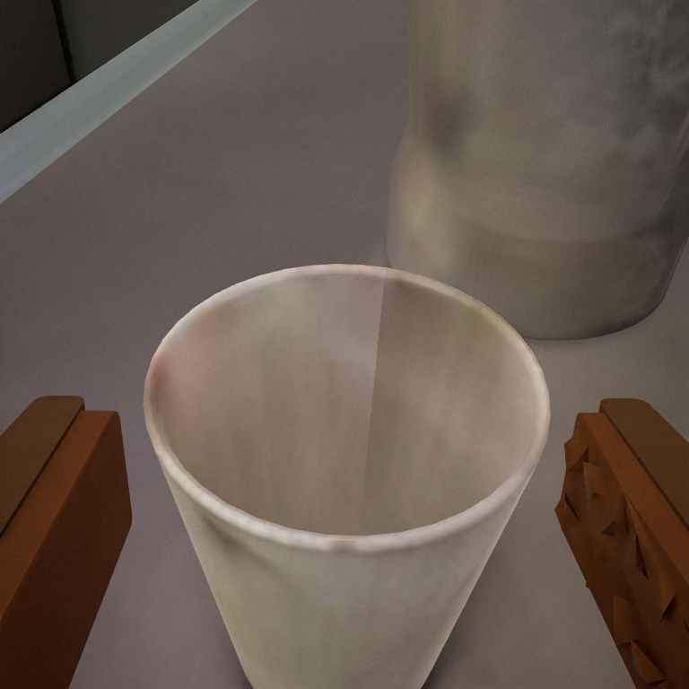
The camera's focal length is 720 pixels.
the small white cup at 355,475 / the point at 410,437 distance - 19 mm
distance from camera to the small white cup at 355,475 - 159 mm
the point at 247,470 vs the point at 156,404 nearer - the point at 156,404
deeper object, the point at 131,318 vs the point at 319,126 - the point at 319,126
